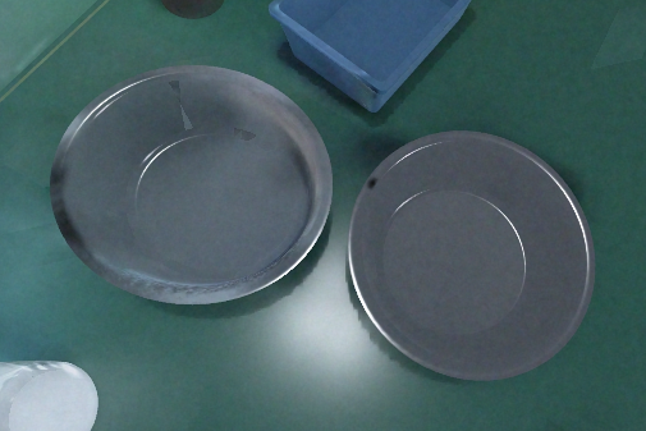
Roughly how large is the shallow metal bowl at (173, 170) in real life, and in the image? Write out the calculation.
True size ≈ 16.1 cm
Edge pixels: (50, 184), (332, 184)
Size in the image = 332 − 50 = 282 px
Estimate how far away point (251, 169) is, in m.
0.324
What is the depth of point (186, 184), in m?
0.315
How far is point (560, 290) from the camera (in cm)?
28.9
